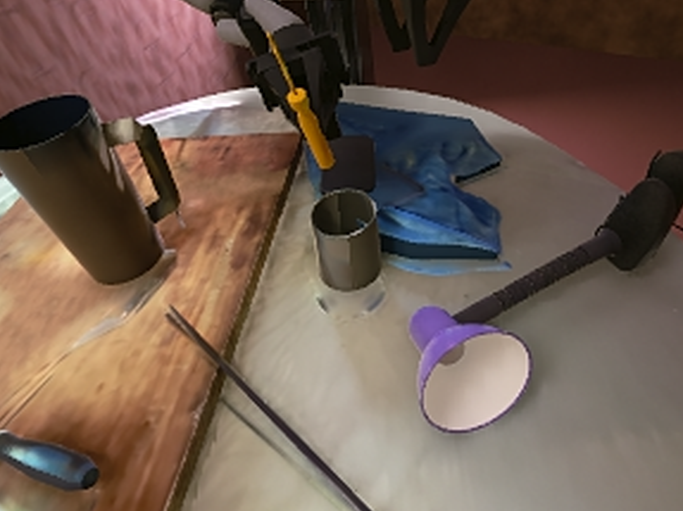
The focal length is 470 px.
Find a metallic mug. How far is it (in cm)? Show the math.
Position in the image: (86, 200)
Endpoints: (42, 220), (151, 126)
Size in pixels = √((151 - 42)² + (220 - 126)²) = 144 px
Real size ≈ 15.5 cm
Depth = focal length · real size / size in pixels = 470 · 15.5 / 144 = 50.6 cm
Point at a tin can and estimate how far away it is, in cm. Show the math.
Position in the image: (346, 250)
Endpoints: (341, 190), (352, 289)
Size in pixels = √((352 - 341)² + (289 - 190)²) = 100 px
Real size ≈ 12.0 cm
Depth = focal length · real size / size in pixels = 470 · 12.0 / 100 = 56.4 cm
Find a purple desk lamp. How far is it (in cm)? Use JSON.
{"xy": [477, 357], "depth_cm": 45.8}
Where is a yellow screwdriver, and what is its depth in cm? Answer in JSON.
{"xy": [303, 103], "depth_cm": 44.2}
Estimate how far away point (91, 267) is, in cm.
57.0
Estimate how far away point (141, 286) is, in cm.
58.6
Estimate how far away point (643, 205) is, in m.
0.455
